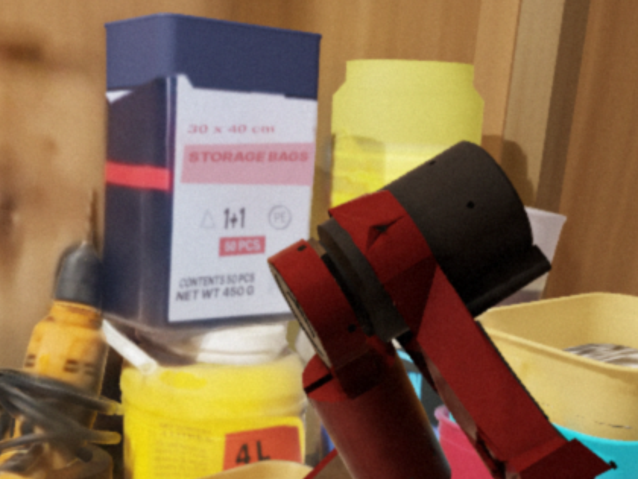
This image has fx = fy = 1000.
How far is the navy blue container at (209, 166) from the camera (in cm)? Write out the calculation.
Actual span ≈ 24.1 cm
Edges: (207, 329), (212, 18)
Span in the image = sqrt((212 - 207)^2 + (329 - 18)^2) = 311 px
Depth = focal length * actual span / span in the image = 1000 * 24.1 / 311 = 77.5 cm
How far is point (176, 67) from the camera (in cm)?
75.4
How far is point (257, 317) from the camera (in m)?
0.843
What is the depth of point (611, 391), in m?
0.607
